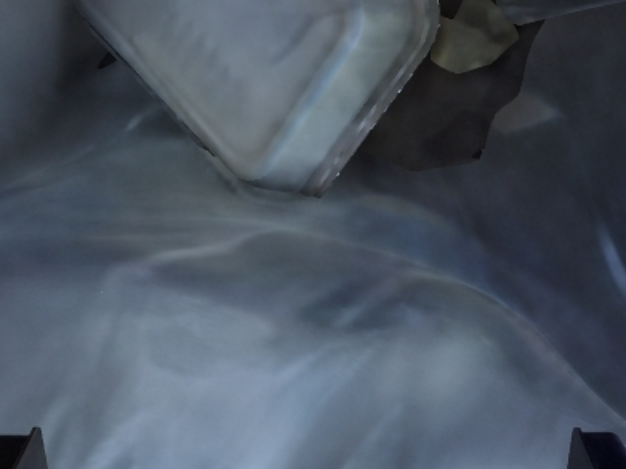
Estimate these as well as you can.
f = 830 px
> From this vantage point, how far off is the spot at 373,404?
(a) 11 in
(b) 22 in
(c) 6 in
a
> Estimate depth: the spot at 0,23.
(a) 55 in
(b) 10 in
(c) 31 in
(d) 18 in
d
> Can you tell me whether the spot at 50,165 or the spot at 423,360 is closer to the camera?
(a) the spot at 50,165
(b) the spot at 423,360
b
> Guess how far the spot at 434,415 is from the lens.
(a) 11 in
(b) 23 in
a
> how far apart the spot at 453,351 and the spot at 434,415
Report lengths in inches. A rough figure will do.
1 in.
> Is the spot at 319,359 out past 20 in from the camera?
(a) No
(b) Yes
a
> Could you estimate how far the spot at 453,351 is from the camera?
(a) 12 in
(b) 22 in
a
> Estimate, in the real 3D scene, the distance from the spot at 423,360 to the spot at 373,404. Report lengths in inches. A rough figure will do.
1 in.
